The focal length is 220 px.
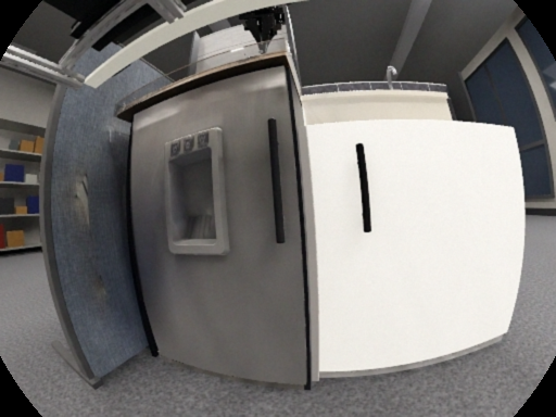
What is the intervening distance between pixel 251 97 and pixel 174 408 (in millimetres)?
567

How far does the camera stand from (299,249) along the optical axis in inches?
11.77

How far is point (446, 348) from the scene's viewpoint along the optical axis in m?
0.273

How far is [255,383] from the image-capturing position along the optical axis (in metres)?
0.334

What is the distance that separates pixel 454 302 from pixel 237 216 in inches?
16.31

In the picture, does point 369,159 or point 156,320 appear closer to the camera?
point 369,159

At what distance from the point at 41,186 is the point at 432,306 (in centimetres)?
75.1

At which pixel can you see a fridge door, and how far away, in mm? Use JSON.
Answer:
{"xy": [229, 131], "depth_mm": 321}

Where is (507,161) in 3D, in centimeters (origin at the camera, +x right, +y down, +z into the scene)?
(44.6, -9.2, 24.2)

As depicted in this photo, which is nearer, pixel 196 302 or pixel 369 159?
pixel 369 159

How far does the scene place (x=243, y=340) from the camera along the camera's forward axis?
321mm

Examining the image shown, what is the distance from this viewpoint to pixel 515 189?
23.9 centimetres

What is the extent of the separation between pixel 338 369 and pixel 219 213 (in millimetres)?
362

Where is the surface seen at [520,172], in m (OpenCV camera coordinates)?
(0.490, -0.073, 0.233)

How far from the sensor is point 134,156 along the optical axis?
1.219 feet

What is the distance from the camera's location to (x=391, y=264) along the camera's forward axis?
12.02 inches

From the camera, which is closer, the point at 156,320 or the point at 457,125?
the point at 457,125

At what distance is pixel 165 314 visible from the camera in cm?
35.9

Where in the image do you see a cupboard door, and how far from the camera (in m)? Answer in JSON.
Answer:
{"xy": [411, 294], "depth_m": 0.296}
